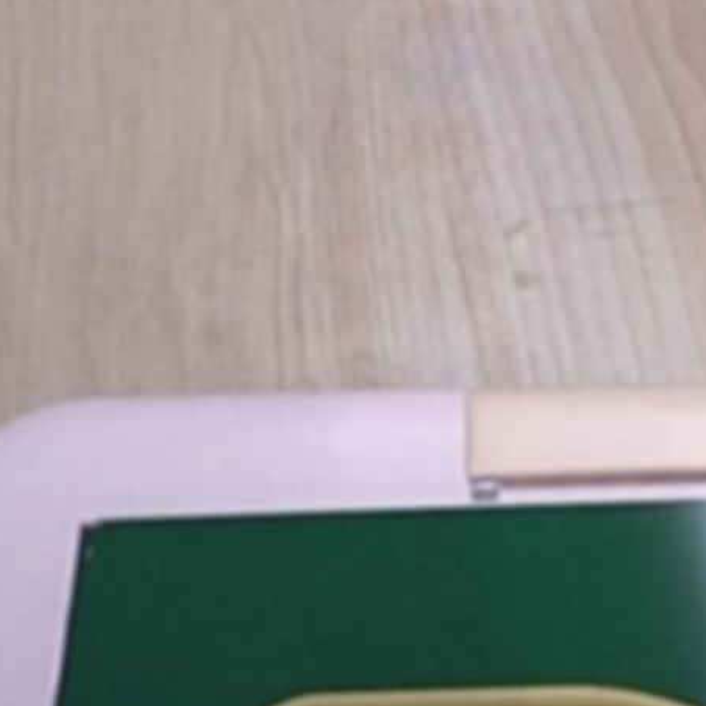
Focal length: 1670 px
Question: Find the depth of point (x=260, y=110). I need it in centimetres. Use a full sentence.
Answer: Point (x=260, y=110) is at a depth of 44.6 cm.

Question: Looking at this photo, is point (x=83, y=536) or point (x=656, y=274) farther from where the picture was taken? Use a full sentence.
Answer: Comparing how far point (x=83, y=536) and point (x=656, y=274) are from the camera, the farther is point (x=656, y=274).

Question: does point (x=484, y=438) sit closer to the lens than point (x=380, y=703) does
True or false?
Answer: False

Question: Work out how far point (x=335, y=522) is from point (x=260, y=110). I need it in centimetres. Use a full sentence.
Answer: Point (x=335, y=522) and point (x=260, y=110) are 32.8 cm apart.

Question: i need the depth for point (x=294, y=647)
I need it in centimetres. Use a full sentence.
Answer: The distance from the camera to point (x=294, y=647) is 12.4 cm.

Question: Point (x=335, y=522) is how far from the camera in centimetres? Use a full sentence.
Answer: In this image, the depth of point (x=335, y=522) is roughly 12.9 cm.

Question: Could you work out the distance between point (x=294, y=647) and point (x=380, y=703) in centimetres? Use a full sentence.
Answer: The distance of point (x=294, y=647) from point (x=380, y=703) is about 0.8 cm.

